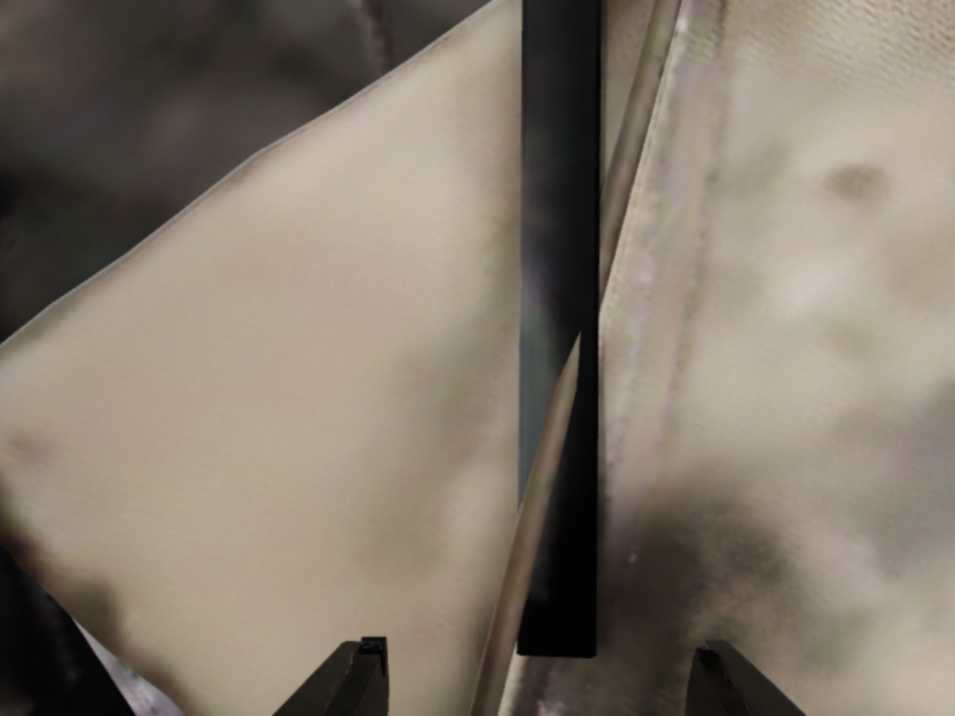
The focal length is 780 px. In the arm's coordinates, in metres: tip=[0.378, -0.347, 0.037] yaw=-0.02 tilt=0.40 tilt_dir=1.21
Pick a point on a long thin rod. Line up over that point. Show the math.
Long thin rod: at (502, 663)
Where the gripper would land: (486, 530)
Gap right in the picture ≈ 0.001 m
Gap up in the picture ≈ -0.020 m
Picture right, in the arm's axes = (cos(yaw), sin(yaw)) = (cos(-0.02), sin(-0.02)) = (1.000, -0.020)
Picture up, in the arm's axes = (-sin(yaw), cos(yaw)) = (0.020, 1.000)
Move = gap right × picture right + gap up × picture up = 0.001 × (1.000, -0.020) + (-0.020) × (0.020, 1.000) = (0.001, -0.020) m
New position = tip + move = (0.378, -0.347) + (0.001, -0.020) = (0.379, -0.367) m
Length of the move = √(0.001² + (-0.020)²) = 0.02002 m
Lined up to begin with (within 0.02 m)? 0.02002 ≥ 0.02, so no
